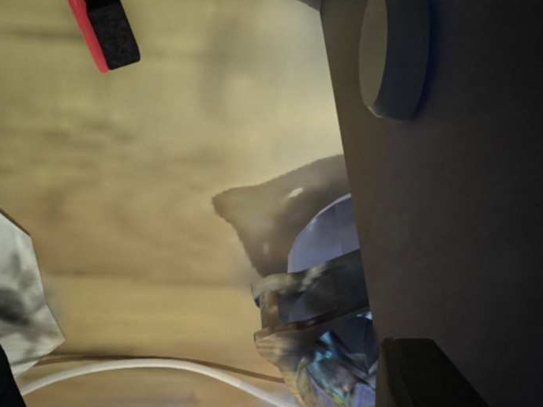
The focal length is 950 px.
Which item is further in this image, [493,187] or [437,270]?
[437,270]

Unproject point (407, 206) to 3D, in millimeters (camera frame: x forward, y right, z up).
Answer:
(203, 29, -1)

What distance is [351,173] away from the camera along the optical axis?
0.260m

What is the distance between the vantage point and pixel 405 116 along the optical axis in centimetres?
20.4

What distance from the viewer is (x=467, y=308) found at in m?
0.163

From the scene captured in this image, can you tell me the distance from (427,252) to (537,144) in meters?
0.055

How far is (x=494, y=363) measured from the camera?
150 millimetres

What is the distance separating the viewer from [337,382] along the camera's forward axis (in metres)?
0.384

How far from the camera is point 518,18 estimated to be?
0.145 metres

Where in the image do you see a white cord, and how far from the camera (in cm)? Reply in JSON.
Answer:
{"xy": [161, 361], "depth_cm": 45.7}

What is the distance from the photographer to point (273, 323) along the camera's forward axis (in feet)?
1.138

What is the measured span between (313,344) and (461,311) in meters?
0.183

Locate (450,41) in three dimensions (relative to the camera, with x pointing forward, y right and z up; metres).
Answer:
(0.178, 0.034, 0.031)

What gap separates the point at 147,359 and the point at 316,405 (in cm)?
10.7

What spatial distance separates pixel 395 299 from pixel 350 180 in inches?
2.33

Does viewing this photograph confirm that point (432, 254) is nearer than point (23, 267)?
Yes

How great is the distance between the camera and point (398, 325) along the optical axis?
0.207 meters

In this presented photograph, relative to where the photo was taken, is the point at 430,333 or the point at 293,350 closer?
the point at 430,333
